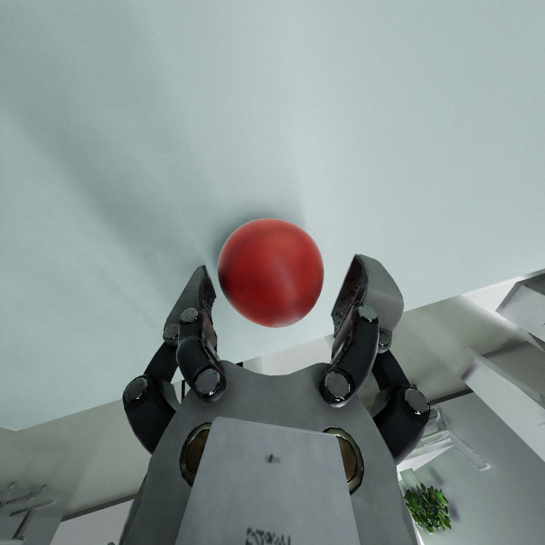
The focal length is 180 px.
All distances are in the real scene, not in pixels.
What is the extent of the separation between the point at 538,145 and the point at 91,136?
1.063 feet

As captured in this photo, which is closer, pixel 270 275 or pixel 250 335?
pixel 270 275

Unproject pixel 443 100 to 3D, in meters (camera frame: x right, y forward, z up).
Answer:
(0.113, 0.117, 0.114)

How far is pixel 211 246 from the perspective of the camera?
14.4 centimetres

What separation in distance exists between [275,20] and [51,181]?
150mm

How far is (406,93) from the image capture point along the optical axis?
112 mm

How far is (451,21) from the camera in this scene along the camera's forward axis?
98 millimetres

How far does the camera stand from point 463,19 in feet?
0.322

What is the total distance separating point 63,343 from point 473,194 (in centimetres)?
40.8

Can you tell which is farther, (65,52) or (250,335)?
(250,335)

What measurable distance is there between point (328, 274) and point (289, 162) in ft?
0.356

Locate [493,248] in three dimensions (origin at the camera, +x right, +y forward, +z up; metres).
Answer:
(0.255, 0.205, 0.027)

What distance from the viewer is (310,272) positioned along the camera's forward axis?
10.0 centimetres

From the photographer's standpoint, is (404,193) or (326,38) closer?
(326,38)

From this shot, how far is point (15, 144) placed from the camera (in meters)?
0.094

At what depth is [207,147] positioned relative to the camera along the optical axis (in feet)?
0.358

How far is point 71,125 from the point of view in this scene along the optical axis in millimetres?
94
